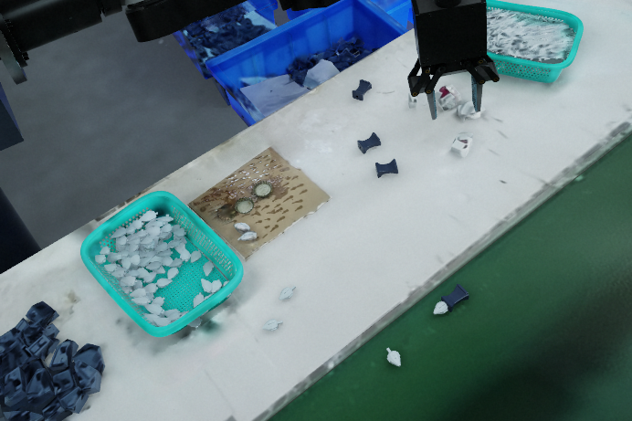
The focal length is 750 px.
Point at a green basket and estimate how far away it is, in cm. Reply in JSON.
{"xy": [166, 200], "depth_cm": 113.0}
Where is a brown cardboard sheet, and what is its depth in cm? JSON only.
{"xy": [297, 195], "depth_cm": 117.6}
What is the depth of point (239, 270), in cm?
102.8
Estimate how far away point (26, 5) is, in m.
0.987
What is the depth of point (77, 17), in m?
1.021
